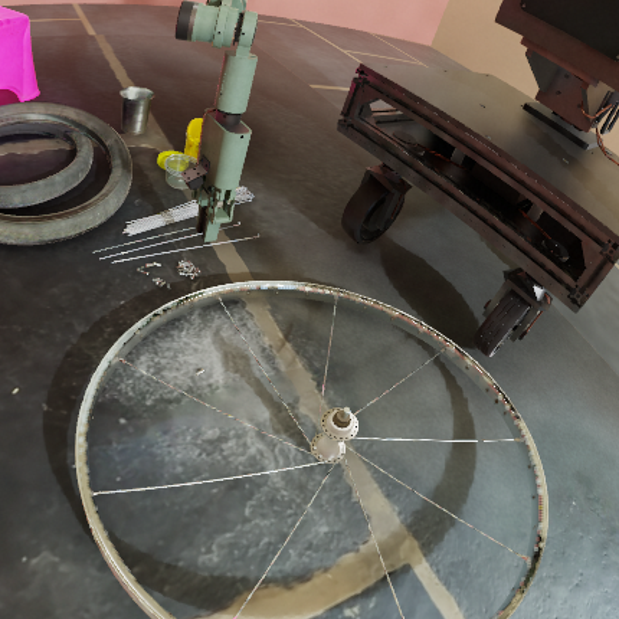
the large black tyre seen at 97,131 depth estimate:
94.2 cm
the spoked bicycle wheel seen at 344,421 z-depth:
55.3 cm
the steel tumbler seen at 133,97 distance from lens:
108.7 cm
estimated depth of the point at 536,265:
68.0 cm
sensor-to-point at 533,249 distance:
67.5 cm
closer to camera (the point at 131,223 vs the point at 218,196):
the point at 218,196
sensor-to-point at 20,100 distance:
108.2 cm
Euclidean distance the large black tyre seen at 97,131 to the spoked bicycle wheel seen at 344,421:
81.2 cm
